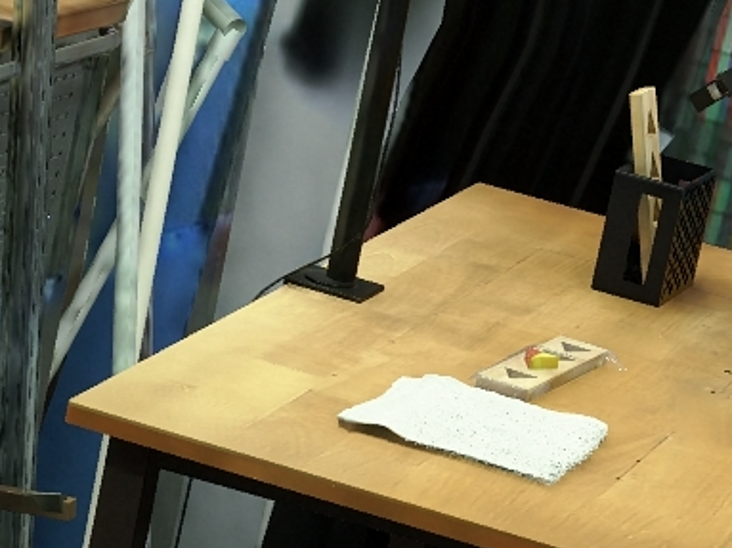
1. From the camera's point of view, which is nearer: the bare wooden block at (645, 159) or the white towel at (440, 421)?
the white towel
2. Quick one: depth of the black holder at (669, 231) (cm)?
Looks like 405 centimetres.
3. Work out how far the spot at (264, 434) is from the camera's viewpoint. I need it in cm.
That's 339 centimetres.
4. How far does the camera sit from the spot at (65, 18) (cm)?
Around 457 centimetres.
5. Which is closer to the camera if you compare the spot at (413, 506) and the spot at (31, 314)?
Should be the spot at (413, 506).
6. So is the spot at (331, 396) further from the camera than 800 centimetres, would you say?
No
